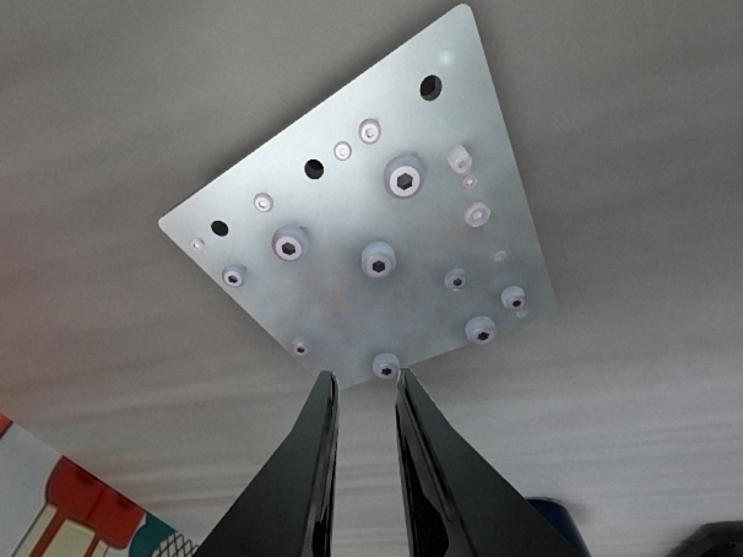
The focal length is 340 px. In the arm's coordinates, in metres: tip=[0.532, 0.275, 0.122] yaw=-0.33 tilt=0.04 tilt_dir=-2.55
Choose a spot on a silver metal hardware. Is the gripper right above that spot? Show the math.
Silver metal hardware: at (289, 269)
Where the gripper would land: (366, 319)
Gap right in the picture ≈ -0.031 m
Gap up in the picture ≈ 0.025 m
Picture right, in the arm's axes = (cos(yaw), sin(yaw)) = (cos(-0.33), sin(-0.33)) = (0.946, -0.324)
Picture up, in the arm's axes = (-sin(yaw), cos(yaw)) = (0.324, 0.946)
Move = gap right × picture right + gap up × picture up = -0.031 × (0.946, -0.324) + 0.025 × (0.324, 0.946) = (-0.021, 0.034) m
New position = tip + move = (0.532, 0.275) + (-0.021, 0.034) = (0.511, 0.309) m
Length of the move = √((-0.021)² + 0.034²) = 0.040 m
Lined up (within 0.02 m)? 0.040 ≥ 0.02, so no
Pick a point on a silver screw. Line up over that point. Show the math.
Silver screw: at (377, 266)
Where the gripper would land: (366, 319)
Gap right in the picture ≈ 0.002 m
Gap up in the picture ≈ 0.030 m
Picture right, in the arm's axes = (cos(yaw), sin(yaw)) = (cos(-0.33), sin(-0.33)) = (0.946, -0.324)
Picture up, in the arm's axes = (-sin(yaw), cos(yaw)) = (0.324, 0.946)
Move = gap right × picture right + gap up × picture up = 0.002 × (0.946, -0.324) + 0.030 × (0.324, 0.946) = (0.012, 0.028) m
New position = tip + move = (0.532, 0.275) + (0.012, 0.028) = (0.544, 0.303) m
Length of the move = √(0.012² + 0.028²) = 0.030 m
Lined up already (within 0.02 m)? 0.030 ≥ 0.02, so no
